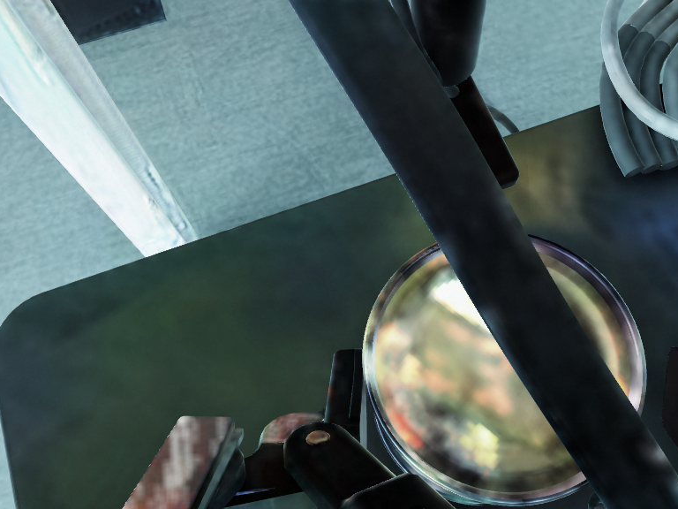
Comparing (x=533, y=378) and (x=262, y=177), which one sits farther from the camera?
(x=262, y=177)

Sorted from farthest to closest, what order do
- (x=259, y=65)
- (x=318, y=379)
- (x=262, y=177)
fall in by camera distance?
(x=259, y=65) > (x=262, y=177) > (x=318, y=379)

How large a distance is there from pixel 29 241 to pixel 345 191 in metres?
0.955

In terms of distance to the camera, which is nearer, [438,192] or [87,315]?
[438,192]

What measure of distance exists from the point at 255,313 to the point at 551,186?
0.103 m

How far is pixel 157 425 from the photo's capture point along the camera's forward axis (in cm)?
19.2

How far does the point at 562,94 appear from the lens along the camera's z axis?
1.082 meters

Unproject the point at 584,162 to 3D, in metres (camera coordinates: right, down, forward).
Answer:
(0.081, -0.030, 0.216)

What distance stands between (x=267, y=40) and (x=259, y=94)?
0.375 ft

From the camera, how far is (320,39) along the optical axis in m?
0.103

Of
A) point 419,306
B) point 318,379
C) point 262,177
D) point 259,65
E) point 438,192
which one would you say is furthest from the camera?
point 259,65

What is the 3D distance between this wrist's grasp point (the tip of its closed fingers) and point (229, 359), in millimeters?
81

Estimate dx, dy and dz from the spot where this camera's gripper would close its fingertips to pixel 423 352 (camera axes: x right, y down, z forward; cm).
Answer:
(-2.3, -0.7, -2.2)

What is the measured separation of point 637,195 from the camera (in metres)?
0.210

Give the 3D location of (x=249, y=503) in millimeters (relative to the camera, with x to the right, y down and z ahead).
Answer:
(-15, 41, 109)

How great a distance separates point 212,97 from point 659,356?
1.023m

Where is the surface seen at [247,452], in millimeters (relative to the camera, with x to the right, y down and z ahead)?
(-26, 56, 188)

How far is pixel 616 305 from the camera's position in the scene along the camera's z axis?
0.465 feet

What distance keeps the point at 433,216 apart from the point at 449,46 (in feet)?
0.311

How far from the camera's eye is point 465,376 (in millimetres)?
142

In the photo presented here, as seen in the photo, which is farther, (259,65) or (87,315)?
(259,65)

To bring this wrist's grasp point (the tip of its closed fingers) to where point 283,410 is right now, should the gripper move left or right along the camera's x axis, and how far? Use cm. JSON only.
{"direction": "left", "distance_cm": 5.8}

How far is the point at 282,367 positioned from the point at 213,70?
1.028 m

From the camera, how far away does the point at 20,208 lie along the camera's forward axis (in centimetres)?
106.3

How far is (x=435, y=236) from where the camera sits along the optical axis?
10.5cm

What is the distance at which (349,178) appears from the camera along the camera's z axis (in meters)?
1.048

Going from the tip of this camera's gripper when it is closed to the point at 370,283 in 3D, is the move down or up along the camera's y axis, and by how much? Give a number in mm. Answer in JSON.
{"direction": "up", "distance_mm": 20}
